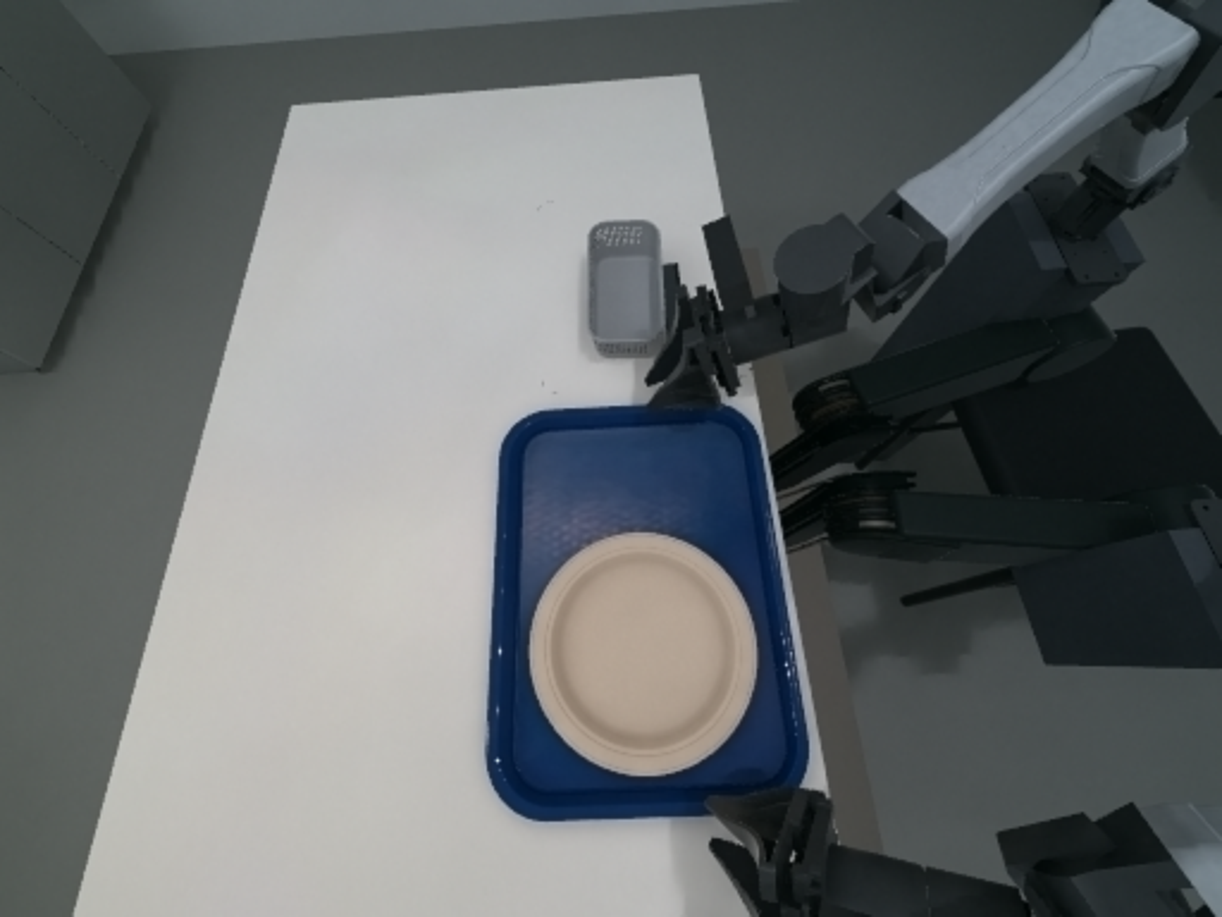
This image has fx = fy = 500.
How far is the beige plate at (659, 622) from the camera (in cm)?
49.1
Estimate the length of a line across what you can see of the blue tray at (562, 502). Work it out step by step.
Physical span ≈ 41.8 cm
Opposite edges: (635, 406), (649, 818)
Apparent span = √((649 - 635)² + (818 - 406)²) = 412 px
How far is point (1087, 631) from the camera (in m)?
0.652
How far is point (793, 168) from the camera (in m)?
1.779
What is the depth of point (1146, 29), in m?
0.350
